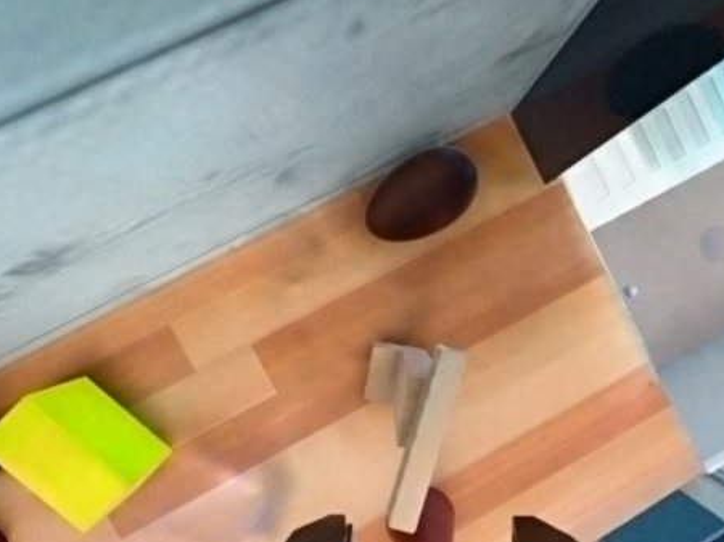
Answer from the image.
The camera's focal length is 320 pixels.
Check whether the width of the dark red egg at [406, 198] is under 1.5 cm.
No.

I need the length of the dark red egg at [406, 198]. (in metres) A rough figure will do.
Somewhere around 0.06 m.

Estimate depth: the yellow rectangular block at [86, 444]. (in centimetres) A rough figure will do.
About 14 cm.

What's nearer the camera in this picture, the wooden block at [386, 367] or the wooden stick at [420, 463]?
the wooden stick

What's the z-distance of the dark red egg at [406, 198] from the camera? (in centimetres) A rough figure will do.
Somewhere near 14 cm.

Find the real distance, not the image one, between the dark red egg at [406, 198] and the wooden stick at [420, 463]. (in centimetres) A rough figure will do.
Somewhere around 11 cm.

